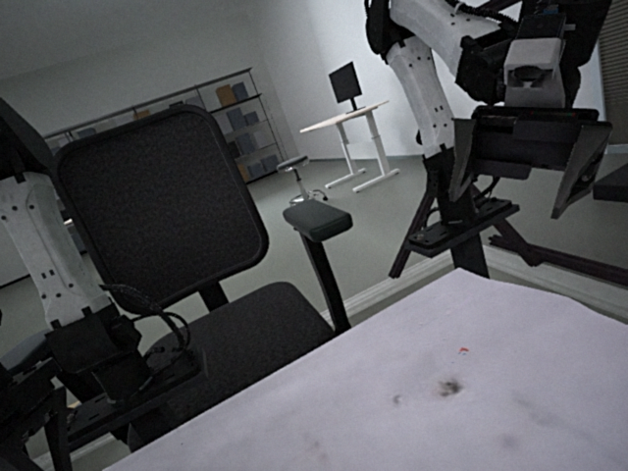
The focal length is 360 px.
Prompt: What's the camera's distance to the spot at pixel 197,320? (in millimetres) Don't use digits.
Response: One thousand eighty-one millimetres

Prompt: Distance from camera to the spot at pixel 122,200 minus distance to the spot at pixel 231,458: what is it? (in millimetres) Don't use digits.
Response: Six hundred fifty-six millimetres

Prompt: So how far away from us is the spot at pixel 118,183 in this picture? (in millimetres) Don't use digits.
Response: One thousand twenty-eight millimetres

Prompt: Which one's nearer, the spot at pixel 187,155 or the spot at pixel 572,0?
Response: The spot at pixel 572,0

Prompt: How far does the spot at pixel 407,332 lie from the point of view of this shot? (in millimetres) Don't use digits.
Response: Four hundred sixty-one millimetres

